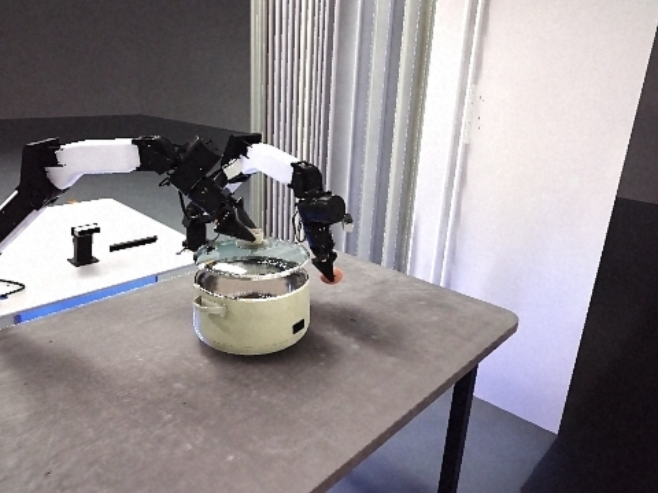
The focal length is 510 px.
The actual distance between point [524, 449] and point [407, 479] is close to 0.492 m.
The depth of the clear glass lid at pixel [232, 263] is 0.960 m.
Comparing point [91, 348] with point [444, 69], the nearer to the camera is point [91, 348].
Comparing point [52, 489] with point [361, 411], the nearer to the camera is point [52, 489].
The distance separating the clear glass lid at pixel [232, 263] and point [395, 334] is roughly 0.407 m.
